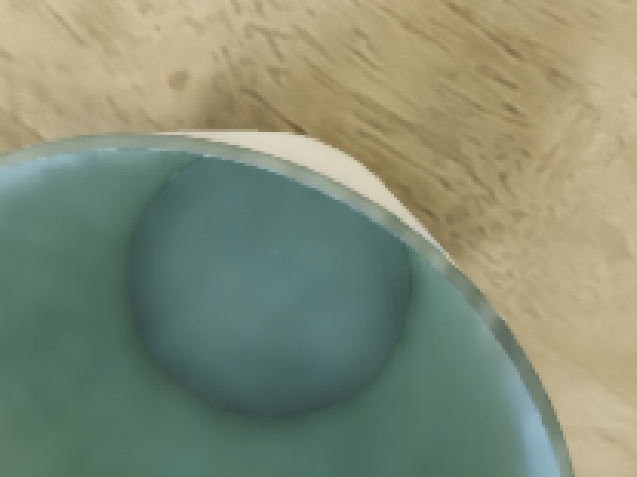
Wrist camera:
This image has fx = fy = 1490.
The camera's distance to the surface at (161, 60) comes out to 27.2 centimeters.
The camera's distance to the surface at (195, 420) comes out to 27.3 centimeters.
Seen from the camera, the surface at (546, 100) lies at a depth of 26.9 centimeters.
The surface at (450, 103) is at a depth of 27.0 centimeters.
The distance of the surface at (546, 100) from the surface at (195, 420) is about 8.6 centimeters.
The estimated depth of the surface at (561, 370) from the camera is 27.8 centimeters.
